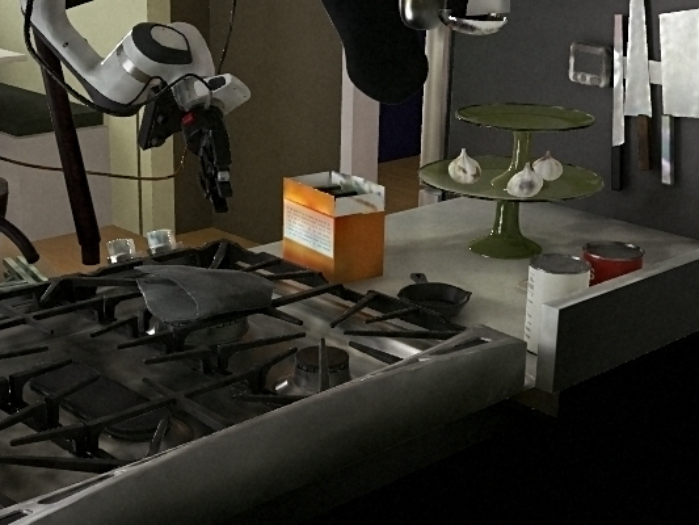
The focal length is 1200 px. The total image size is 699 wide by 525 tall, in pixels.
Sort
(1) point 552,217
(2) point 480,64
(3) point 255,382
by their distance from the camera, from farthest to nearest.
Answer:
(2) point 480,64
(1) point 552,217
(3) point 255,382

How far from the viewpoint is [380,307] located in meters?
1.543

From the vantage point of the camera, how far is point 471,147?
227.6 centimetres

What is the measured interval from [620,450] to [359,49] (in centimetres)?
59.2

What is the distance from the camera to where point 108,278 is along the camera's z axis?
5.160ft

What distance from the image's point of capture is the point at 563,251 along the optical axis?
6.192ft

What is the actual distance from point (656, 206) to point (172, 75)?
0.834 m

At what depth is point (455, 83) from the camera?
7.459ft

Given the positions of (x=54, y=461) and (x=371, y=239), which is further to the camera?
(x=371, y=239)

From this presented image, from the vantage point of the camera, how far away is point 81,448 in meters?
1.159

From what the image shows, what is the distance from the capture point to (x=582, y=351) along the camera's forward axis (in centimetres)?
138.2

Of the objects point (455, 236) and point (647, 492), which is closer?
point (647, 492)

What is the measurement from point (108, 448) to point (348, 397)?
0.278 metres

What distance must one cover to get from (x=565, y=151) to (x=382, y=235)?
0.538 m

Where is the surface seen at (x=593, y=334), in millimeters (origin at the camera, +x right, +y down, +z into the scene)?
(280, 82, 1389)

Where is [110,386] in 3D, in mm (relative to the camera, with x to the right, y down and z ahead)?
(-271, 141, 1364)

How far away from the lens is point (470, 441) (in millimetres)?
1325

